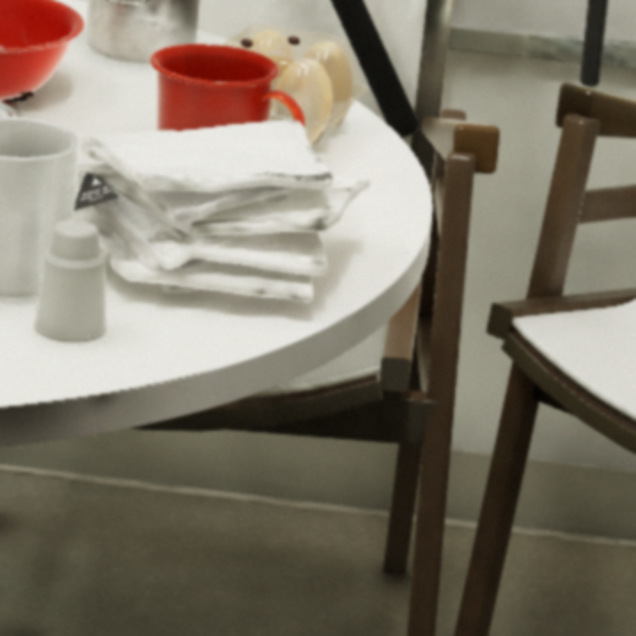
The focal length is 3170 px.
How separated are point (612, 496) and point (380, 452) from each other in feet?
0.824

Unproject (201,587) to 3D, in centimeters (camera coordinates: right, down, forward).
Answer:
(-12.0, 27.5, 325.2)

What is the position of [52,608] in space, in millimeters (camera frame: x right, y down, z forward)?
(-266, 291, 3182)

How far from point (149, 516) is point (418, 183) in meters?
1.138

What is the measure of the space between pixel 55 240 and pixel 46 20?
0.522 metres

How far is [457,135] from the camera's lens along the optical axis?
2.761 metres

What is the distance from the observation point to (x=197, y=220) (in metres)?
2.072

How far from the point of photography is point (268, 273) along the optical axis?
207.9cm

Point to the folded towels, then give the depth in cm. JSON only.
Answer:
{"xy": [178, 167], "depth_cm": 208.2}

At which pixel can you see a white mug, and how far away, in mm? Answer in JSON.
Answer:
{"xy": [6, 218], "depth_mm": 2034}

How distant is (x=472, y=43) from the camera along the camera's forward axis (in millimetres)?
3215

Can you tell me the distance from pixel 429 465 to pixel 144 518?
63.8cm

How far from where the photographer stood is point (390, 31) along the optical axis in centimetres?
310.3

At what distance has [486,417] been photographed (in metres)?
3.391

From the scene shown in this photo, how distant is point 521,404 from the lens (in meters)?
2.940

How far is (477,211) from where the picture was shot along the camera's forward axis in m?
3.304
